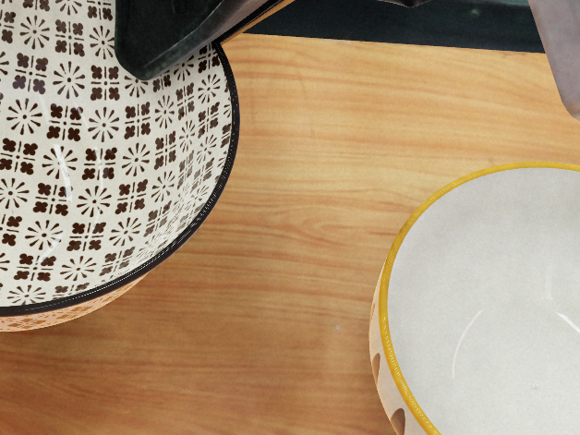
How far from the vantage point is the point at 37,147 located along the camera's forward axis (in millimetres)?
361

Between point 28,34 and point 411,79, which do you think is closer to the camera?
point 28,34

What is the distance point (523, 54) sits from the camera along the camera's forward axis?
0.465 m

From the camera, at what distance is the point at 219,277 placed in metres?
0.395

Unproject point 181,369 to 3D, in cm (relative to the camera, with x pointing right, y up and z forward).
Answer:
(-3.3, -4.6, 37.5)

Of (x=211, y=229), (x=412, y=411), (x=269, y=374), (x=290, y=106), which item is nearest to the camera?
(x=412, y=411)

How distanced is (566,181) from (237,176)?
4.31 inches

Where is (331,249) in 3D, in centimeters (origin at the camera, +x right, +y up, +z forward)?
(1.3, -1.1, 40.6)

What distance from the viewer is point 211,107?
326 millimetres

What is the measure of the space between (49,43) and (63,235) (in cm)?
5.6

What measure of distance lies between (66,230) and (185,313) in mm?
54

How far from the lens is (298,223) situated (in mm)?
410

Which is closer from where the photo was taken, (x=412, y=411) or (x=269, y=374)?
(x=412, y=411)

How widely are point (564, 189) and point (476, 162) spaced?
0.198ft

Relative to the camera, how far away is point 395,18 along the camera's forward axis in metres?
0.478

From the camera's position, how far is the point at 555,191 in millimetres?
379

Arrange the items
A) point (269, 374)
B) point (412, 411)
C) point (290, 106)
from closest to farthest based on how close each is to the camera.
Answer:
1. point (412, 411)
2. point (269, 374)
3. point (290, 106)

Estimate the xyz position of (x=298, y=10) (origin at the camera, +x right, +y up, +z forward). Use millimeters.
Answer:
(3, 79, 473)

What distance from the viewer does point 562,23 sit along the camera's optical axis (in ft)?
0.730

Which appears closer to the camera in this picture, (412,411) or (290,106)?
(412,411)

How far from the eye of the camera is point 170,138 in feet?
1.131

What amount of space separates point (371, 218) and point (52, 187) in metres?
0.113

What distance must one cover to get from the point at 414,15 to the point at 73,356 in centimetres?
19.7
